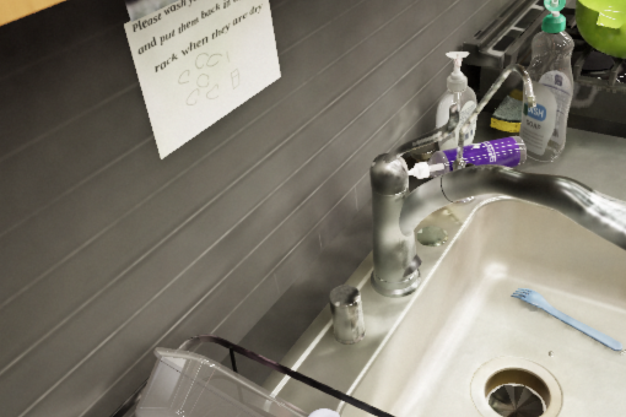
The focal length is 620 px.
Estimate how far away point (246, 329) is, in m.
0.731
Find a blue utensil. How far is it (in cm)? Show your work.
Position in the image: (602, 337)
Edges: (517, 290), (622, 346)
Size in the image = √((622 - 517)² + (346 - 290)²) = 119 px
True size ≈ 16.8 cm
Distance from the camera = focal length · true size / size in the image = 620 · 16.8 / 119 = 87.5 cm
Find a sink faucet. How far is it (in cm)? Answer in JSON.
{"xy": [606, 216], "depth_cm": 57.7}
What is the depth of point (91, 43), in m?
0.456
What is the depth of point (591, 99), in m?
1.014
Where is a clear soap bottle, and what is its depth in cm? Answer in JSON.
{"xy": [548, 129], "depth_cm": 94.1}
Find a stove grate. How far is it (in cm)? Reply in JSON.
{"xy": [575, 74], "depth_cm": 101.2}
